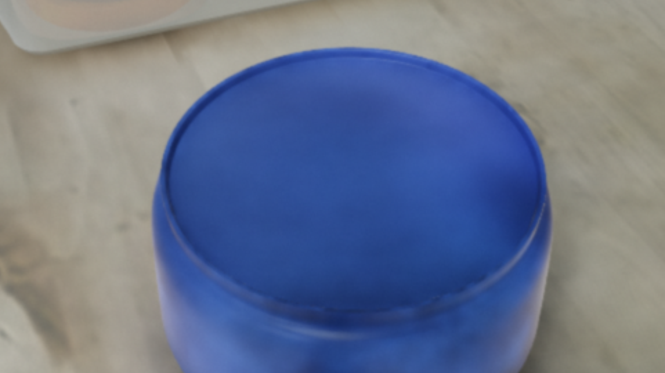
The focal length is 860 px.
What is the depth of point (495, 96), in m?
0.229
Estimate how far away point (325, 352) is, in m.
0.185
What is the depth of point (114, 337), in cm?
23.3
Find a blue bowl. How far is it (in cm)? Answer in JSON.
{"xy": [418, 297], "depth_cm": 18.6}
